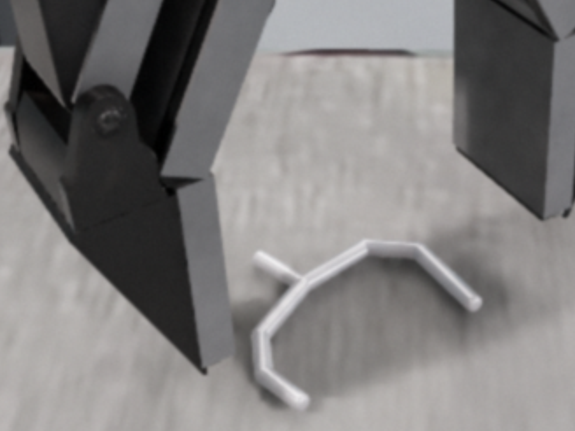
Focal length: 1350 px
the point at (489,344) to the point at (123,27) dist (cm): 9.4
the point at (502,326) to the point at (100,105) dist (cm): 9.4
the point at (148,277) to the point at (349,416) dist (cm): 4.7
